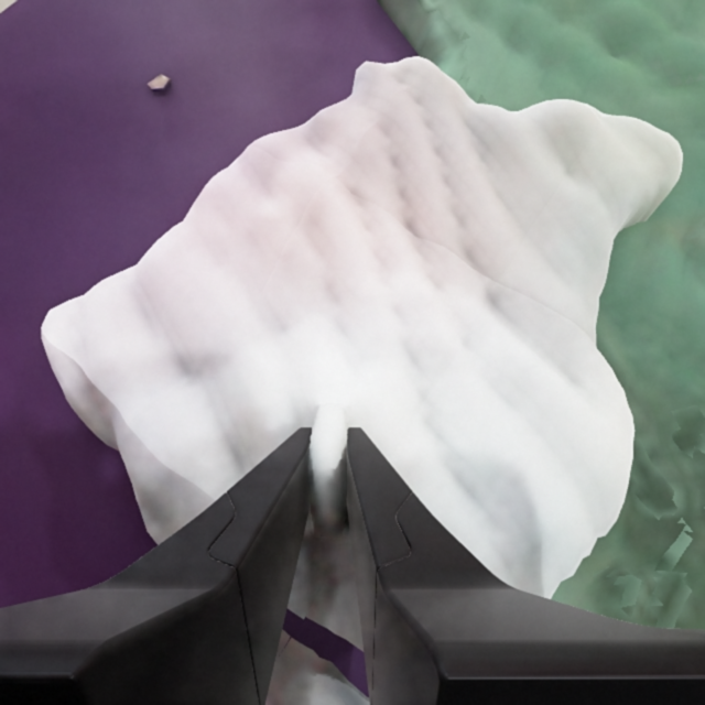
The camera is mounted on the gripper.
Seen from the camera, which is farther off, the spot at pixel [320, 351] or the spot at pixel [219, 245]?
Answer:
spot at pixel [219, 245]
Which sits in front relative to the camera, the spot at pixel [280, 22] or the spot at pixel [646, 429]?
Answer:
spot at pixel [646, 429]
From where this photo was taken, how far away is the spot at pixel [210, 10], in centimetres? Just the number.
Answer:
22.4
